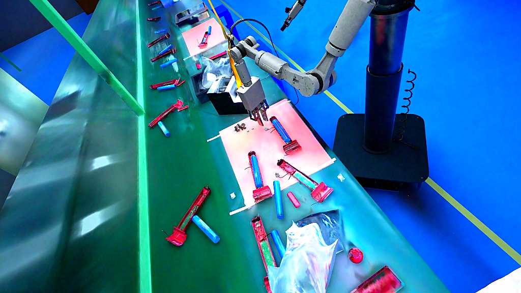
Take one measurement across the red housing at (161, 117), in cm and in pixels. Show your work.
Actual span ≈ 23.7 cm
Edges: (150, 127), (181, 101)
Apparent span = sqrt((181 - 150)^2 + (127 - 101)^2) = 40 px
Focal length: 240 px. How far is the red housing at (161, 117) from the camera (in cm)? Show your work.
Distance = focal length * actual span / apparent span = 240 * 23.7 / 40 = 142.2 cm
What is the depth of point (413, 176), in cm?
132.2
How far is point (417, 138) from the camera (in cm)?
146.0
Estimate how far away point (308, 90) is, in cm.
69.8
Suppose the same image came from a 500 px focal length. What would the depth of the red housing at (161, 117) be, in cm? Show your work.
Distance = focal length * actual span / apparent span = 500 * 23.7 / 40 = 296.2 cm
